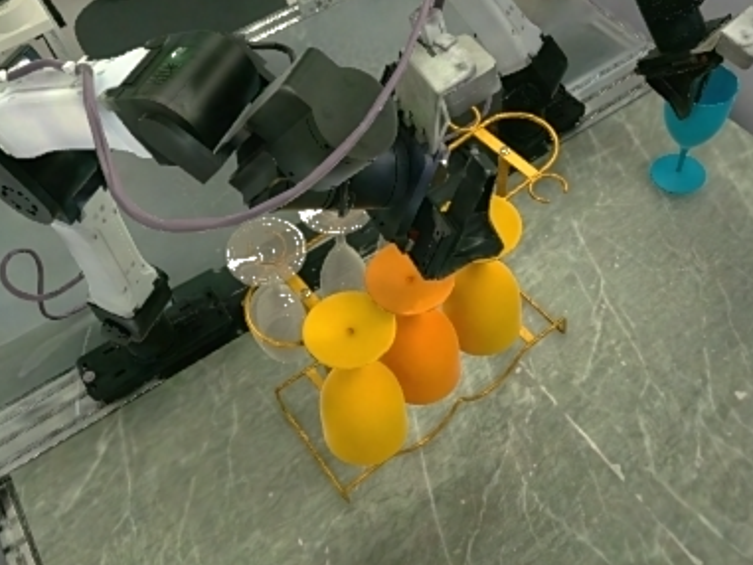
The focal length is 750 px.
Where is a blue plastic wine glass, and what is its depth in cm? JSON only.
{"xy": [688, 131], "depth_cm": 95.4}
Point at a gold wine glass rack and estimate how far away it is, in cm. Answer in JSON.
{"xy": [497, 145], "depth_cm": 70.7}
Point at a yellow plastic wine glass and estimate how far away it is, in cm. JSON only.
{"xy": [362, 390], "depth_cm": 65.0}
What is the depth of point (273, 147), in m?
0.458
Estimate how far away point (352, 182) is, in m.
0.508
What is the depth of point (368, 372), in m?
0.652
